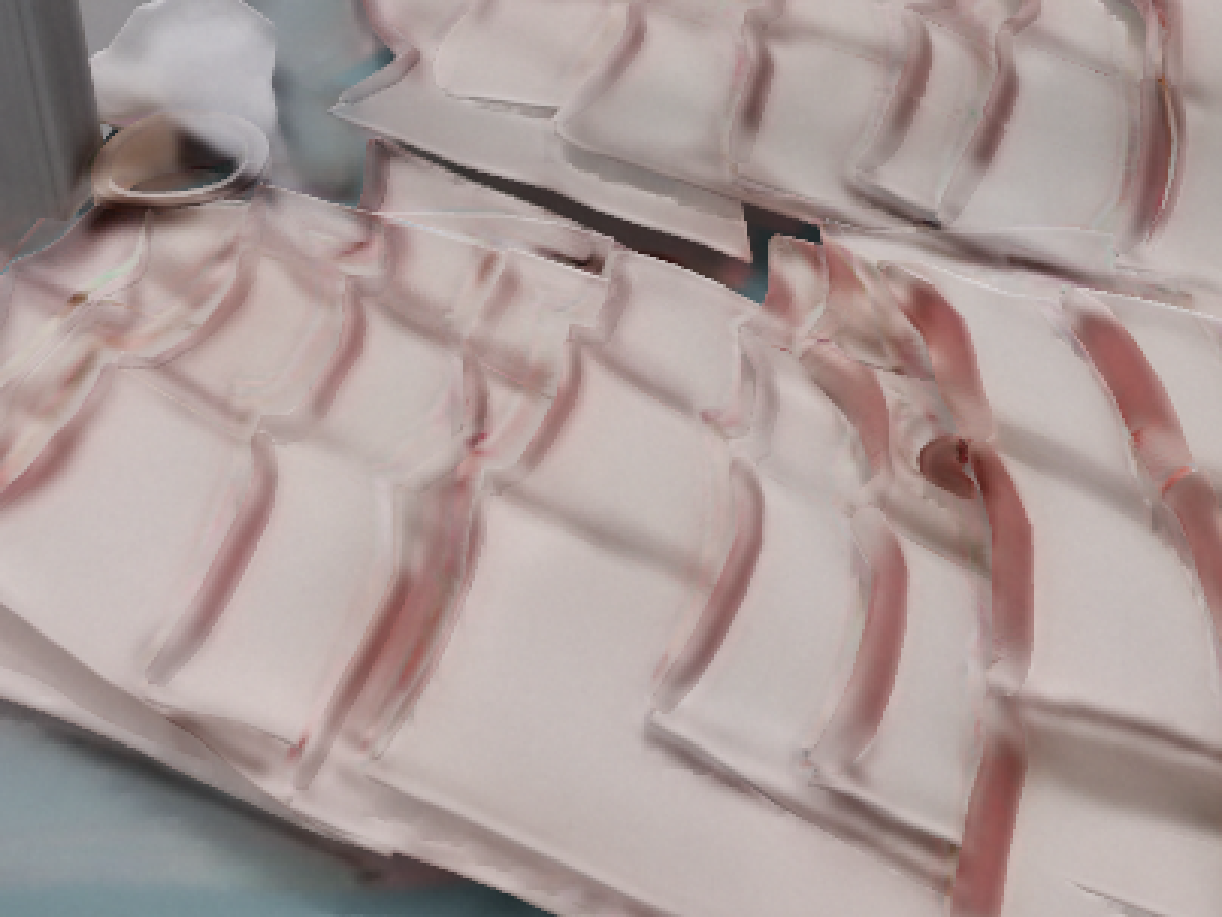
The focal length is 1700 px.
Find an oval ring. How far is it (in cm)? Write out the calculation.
Location: (182, 140)
Endpoints: (90, 168), (268, 152)
Apparent size = √((268 − 90)² + (168 − 152)²) = 179 px
True size ≈ 7.9 cm
Distance from the camera = focal length × true size / apparent size = 1700 × 7.9 / 179 = 75.0 cm
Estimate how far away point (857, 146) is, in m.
0.72
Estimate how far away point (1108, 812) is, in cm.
48.5
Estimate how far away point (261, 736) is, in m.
0.51
